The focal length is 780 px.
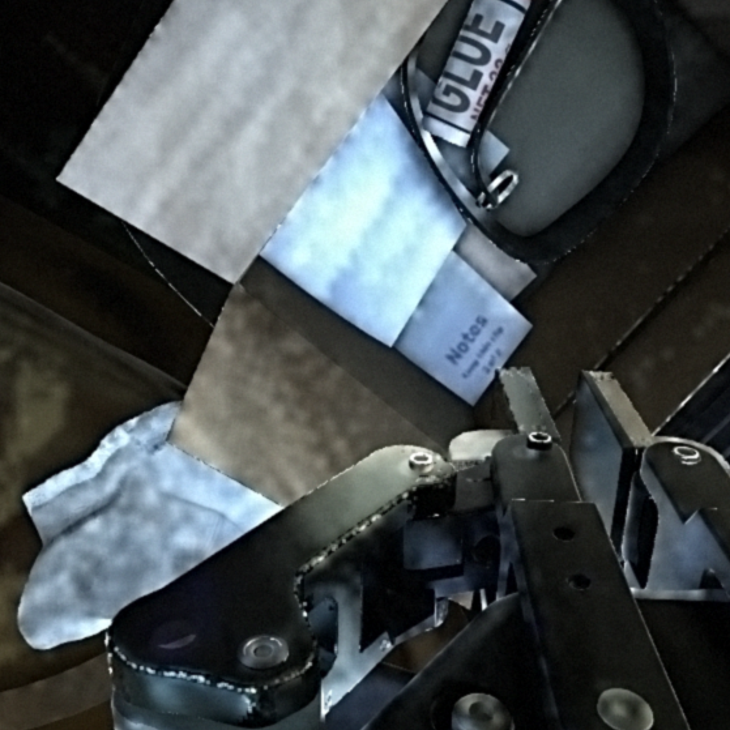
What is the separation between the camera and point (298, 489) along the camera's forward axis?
422mm

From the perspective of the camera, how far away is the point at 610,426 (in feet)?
0.464

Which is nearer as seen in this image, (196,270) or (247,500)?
(196,270)

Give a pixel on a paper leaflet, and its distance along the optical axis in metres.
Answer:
(477, 316), 0.579 metres

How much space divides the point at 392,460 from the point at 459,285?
1.527ft

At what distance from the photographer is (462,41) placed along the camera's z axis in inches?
20.17

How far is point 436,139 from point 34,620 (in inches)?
18.77

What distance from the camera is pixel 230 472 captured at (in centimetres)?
40.1

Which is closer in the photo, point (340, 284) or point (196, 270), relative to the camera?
point (340, 284)

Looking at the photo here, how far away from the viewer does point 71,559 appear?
2.083ft

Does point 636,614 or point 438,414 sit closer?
point 636,614

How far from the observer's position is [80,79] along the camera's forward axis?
0.957 metres

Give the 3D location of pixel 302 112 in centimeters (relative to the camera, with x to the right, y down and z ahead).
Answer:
(-3.3, -13.2, 40.8)

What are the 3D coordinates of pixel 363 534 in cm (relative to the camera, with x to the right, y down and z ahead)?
(0.0, 2.3, 10.5)

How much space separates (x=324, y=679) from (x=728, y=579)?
5.3 centimetres

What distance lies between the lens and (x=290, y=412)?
441mm

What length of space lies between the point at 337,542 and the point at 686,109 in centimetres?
56.2

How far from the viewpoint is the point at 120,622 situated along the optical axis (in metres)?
0.086

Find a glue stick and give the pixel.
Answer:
[476,37]
